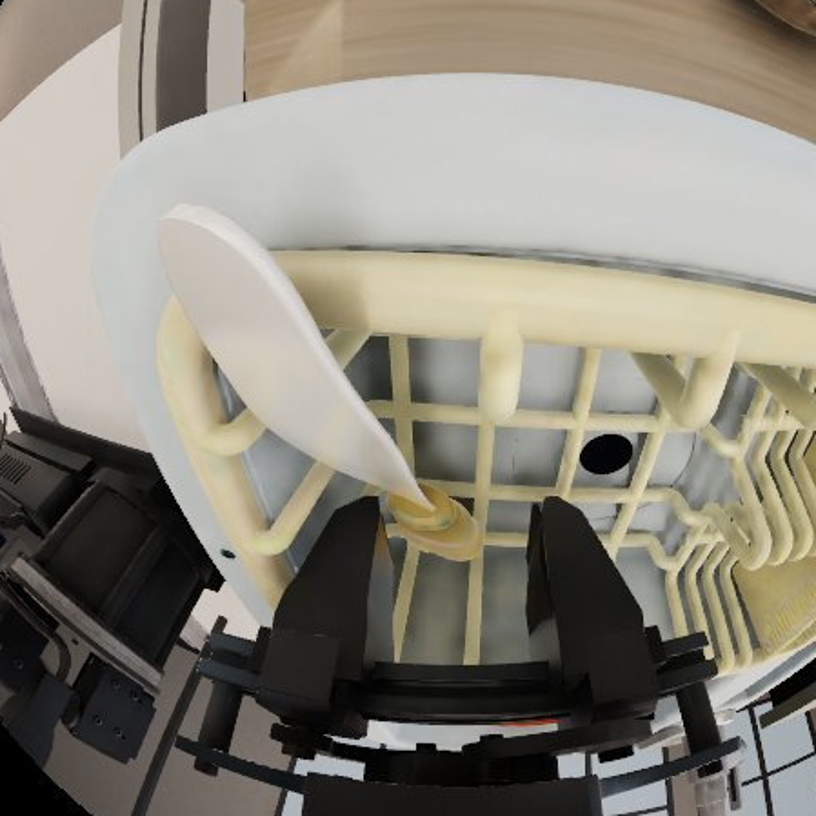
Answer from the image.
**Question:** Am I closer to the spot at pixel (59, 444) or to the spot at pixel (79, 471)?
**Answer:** The spot at pixel (79, 471).

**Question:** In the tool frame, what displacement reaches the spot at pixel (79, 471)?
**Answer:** 203 mm to the left, 36 mm down, 33 mm forward.

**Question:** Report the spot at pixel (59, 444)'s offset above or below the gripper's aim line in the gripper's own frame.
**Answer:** 44 mm down.

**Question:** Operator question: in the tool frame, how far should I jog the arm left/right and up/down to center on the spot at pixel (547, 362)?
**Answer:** 24 mm to the right, 32 mm up.

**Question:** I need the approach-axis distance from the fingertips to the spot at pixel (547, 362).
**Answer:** Roughly 30 mm.

